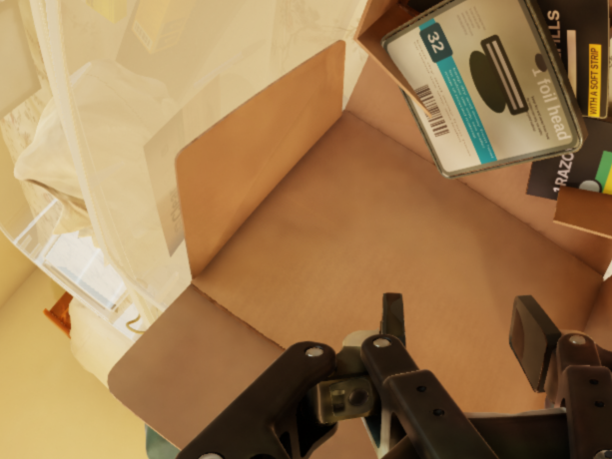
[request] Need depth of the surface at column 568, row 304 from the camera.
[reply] Approx. 320 millimetres.
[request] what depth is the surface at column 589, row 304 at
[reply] Approx. 322 millimetres.
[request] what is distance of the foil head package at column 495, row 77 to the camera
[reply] Approx. 222 millimetres.
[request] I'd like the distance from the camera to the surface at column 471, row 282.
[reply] Approx. 319 millimetres.
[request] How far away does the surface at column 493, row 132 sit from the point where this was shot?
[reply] Approx. 243 millimetres.
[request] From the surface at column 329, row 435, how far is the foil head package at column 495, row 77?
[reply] Approx. 205 millimetres.
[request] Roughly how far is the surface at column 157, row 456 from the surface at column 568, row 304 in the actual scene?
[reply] Approx. 372 millimetres.
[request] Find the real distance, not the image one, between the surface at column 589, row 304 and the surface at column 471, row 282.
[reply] Approx. 119 millimetres.
